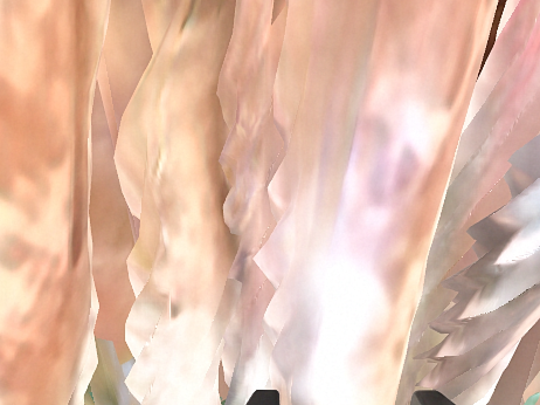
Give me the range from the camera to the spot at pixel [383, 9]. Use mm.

Roughly 47 millimetres.

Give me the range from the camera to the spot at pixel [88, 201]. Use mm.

Roughly 67 millimetres.

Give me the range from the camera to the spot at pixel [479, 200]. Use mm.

Roughly 74 millimetres.

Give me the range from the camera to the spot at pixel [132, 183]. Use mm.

Roughly 79 millimetres.

